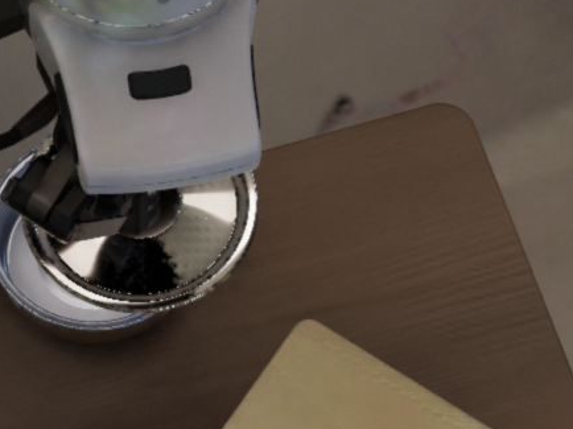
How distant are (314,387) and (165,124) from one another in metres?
0.245

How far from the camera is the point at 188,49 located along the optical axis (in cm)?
106.5

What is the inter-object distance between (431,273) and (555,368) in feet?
0.235

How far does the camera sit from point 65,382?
4.559ft

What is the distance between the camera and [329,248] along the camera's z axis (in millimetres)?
1423

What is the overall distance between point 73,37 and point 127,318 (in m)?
0.327

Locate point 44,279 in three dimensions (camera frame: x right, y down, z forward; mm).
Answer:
(-111, 30, 1409)

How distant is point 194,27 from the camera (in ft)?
3.491

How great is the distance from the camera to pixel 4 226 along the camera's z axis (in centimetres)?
141.6

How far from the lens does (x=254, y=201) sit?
128.3 centimetres

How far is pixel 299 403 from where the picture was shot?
1.273m

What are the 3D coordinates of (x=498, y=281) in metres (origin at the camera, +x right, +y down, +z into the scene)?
(0.097, 0.031, 1.420)

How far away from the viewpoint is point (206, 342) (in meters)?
1.401

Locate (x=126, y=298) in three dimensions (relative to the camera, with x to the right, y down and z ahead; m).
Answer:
(-0.065, 0.035, 1.262)

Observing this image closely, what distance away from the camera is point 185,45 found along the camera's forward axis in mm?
1065
